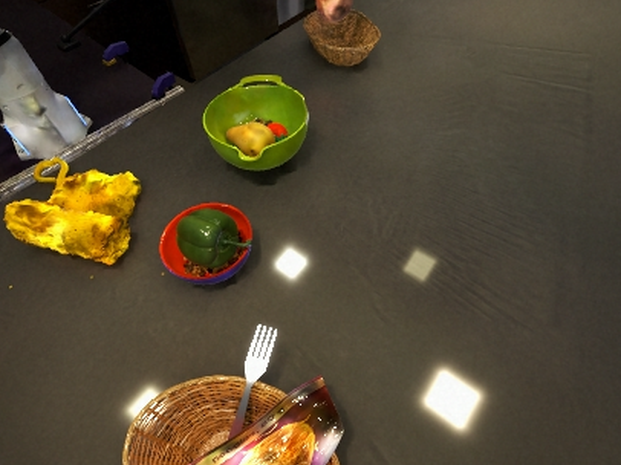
Does the wicker basket seen at column 334, row 39 lie beyond 40 centimeters of the camera?
=> yes
Which object, the point at column 146, row 58 or the green bowl seen at column 276, row 100, has more distance to the camera?
=> point at column 146, row 58
Quick one: the point at column 13, row 318 or the point at column 560, row 179, which is farther out from the camera?
=> point at column 560, row 179
Tell me the distance from the viewpoint to the green bell pepper seen at column 201, row 243. (in cm)
=> 43.9
The point at column 354, row 162: how much farther than the point at column 115, row 239? (in cm)
=> 14.9
camera to the point at column 153, row 162 distance pls
(in cm)
=> 65.7
Work out how far the point at column 369, row 136 is from the camera's viewpoint. (in cm)
=> 69.1
